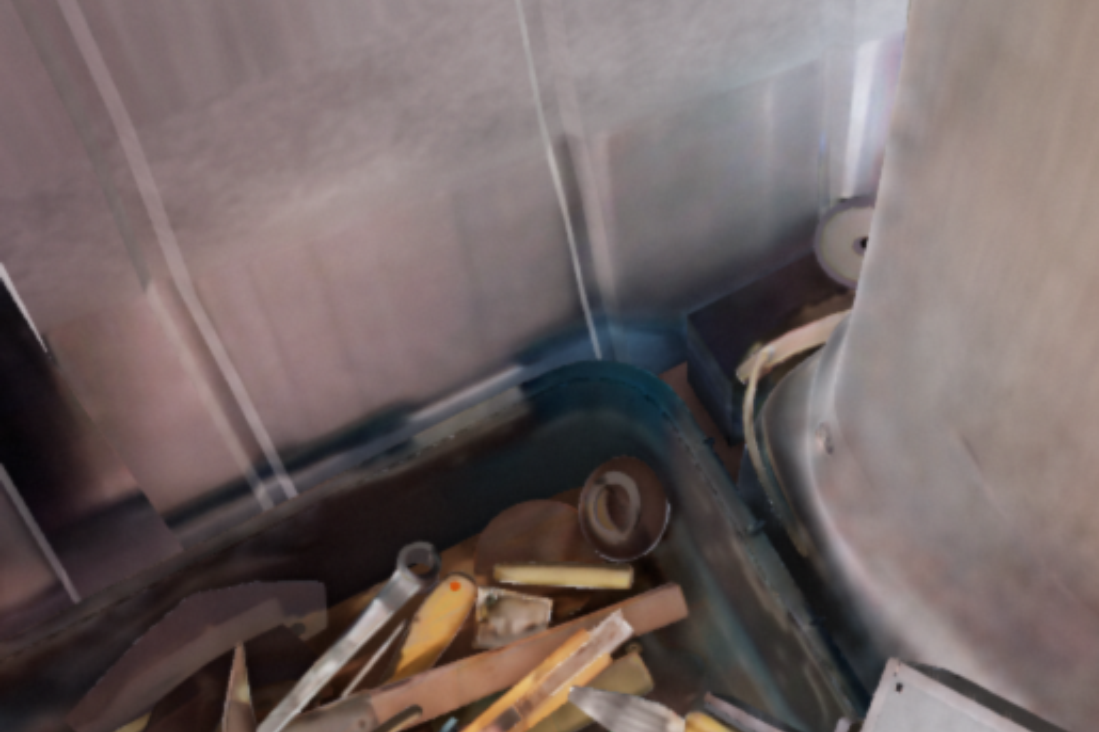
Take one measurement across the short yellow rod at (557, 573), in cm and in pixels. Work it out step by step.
Physical size ~ 9.3 cm
Opposite edges: (495, 570), (633, 577)
Size in the image = sqrt((633 - 495)**2 + (577 - 570)**2) = 138 px
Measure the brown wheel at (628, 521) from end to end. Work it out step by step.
Physical size ~ 7.0 cm
Opposite edges: (600, 465), (645, 554)
Size in the image = sqrt((645 - 600)**2 + (554 - 465)**2) = 100 px
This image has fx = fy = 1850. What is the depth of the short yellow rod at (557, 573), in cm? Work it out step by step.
Distance = focal length * physical size / size in the image = 1850 * 9.3 / 138 = 124.7 cm
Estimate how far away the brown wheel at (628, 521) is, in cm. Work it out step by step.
Distance = focal length * physical size / size in the image = 1850 * 7.0 / 100 = 129.5 cm
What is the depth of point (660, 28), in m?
1.01
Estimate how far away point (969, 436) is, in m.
0.82
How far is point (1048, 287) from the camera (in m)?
0.70
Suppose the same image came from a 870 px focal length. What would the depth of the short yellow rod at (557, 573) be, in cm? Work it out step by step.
Distance = focal length * physical size / size in the image = 870 * 9.3 / 138 = 58.6 cm
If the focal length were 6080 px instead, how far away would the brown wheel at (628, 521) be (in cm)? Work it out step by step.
Distance = focal length * physical size / size in the image = 6080 * 7.0 / 100 = 425.6 cm
